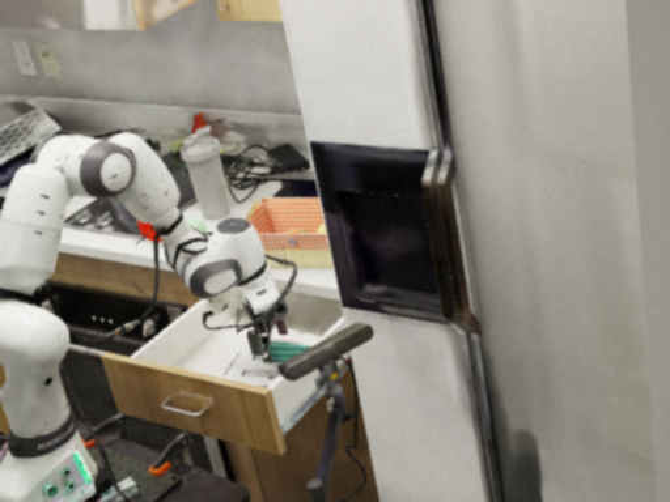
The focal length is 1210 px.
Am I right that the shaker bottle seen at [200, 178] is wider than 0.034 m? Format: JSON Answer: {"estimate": true}
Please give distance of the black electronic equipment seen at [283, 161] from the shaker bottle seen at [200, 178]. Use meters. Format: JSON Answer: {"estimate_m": 0.32}
